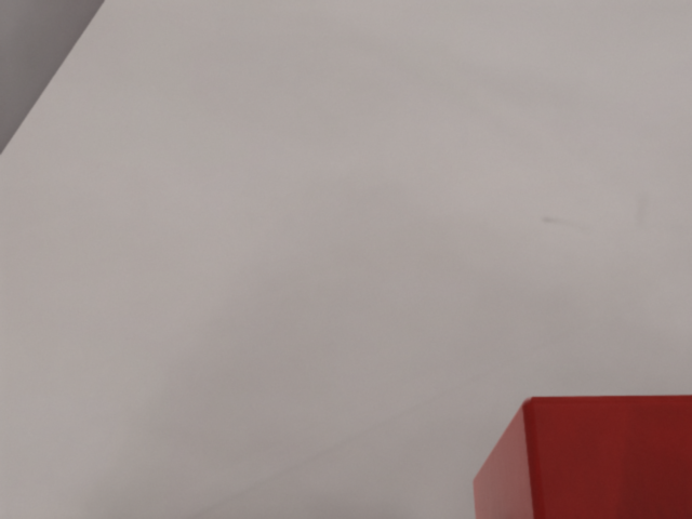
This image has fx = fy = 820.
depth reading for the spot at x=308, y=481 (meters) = 0.220
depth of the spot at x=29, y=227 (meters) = 0.259
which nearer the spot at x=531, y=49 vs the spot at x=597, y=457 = spot at x=597, y=457
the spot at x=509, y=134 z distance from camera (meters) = 0.265
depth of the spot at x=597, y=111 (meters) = 0.267
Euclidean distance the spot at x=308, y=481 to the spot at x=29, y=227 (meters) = 0.120
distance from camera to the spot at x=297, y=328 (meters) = 0.240
